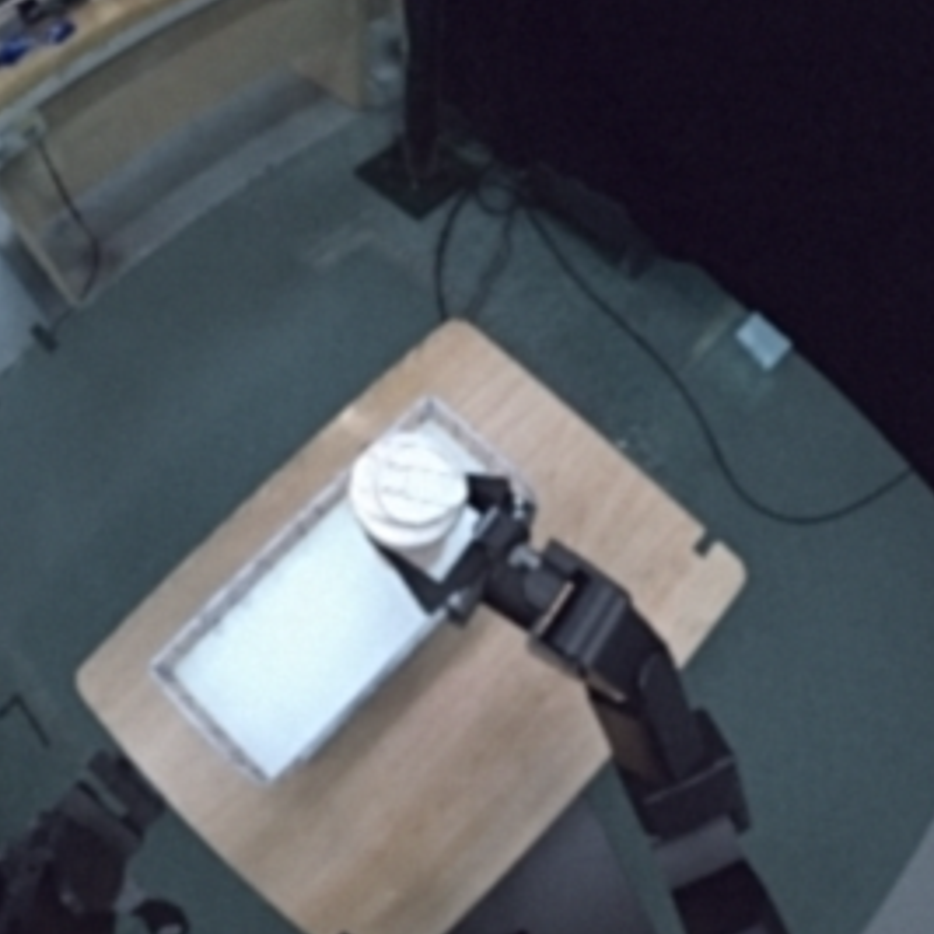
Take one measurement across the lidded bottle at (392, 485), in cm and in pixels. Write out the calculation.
Physical size ~ 8.4 cm
Edge pixels: (353, 466), (461, 520)
Apparent size = sqrt((461 - 353)**2 + (520 - 466)**2) = 121 px
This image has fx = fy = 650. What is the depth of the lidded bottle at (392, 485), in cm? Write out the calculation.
Depth = focal length * physical size / apparent size = 650 * 8.4 / 121 = 45.1 cm
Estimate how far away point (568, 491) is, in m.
0.92
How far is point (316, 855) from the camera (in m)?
0.71
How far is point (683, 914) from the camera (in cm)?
49.0
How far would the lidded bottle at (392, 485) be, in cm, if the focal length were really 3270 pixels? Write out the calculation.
Depth = focal length * physical size / apparent size = 3270 * 8.4 / 121 = 227.0 cm
